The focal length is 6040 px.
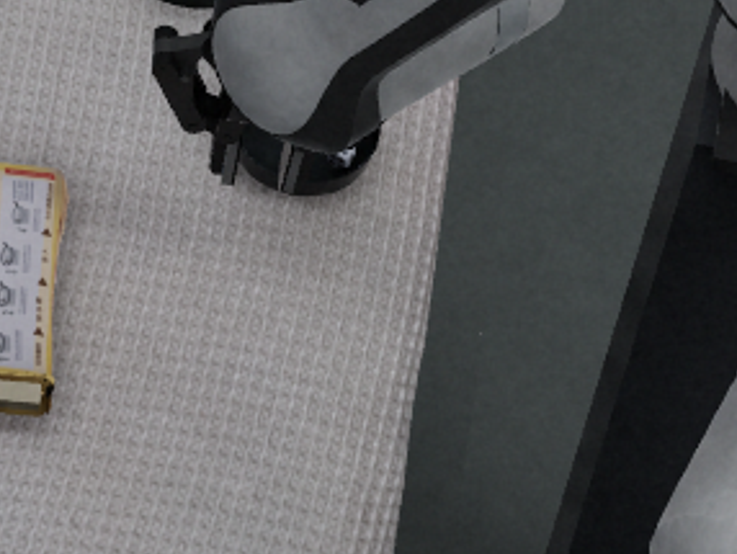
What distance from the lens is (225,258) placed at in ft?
10.320

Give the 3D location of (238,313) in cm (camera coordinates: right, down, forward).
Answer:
(-6.7, 1.9, 312.6)

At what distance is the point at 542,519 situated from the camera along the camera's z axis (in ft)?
12.851

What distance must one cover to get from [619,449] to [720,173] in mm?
262

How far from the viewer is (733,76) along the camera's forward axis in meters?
3.250

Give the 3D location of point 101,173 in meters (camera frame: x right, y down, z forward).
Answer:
(-0.140, -0.054, 3.167)

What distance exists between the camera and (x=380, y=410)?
310.2 cm

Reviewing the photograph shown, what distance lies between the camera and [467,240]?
4045 millimetres

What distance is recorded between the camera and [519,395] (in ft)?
13.038

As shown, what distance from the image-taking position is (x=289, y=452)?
3.077 metres

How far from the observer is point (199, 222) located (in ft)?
10.358

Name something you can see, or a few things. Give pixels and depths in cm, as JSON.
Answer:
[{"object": "yellow box", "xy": [6, 310], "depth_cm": 307.9}]
